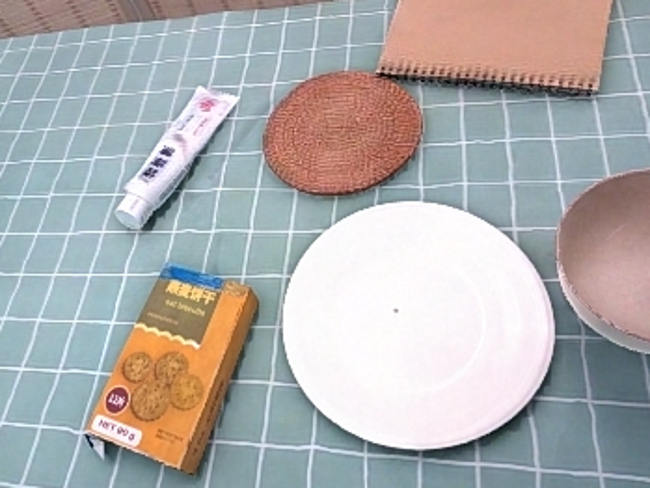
the brown woven round coaster near (x=310, y=125) depth value:
21.4 inches
the white plate near (x=425, y=334) to the spot at pixel (x=349, y=2) straight line:
16.2 inches
Euclidean the brown spiral notebook near (x=485, y=10)–the white toothpaste tube near (x=200, y=120):
12.6 inches
depth order the brown spiral notebook near (x=485, y=10) vs the white plate near (x=425, y=334) - farther:
The brown spiral notebook
the spot at pixel (x=213, y=235) depth value:
19.9 inches
farther one between the spot at pixel (x=390, y=220) and the white toothpaste tube near (x=200, y=120):
The white toothpaste tube near (x=200, y=120)
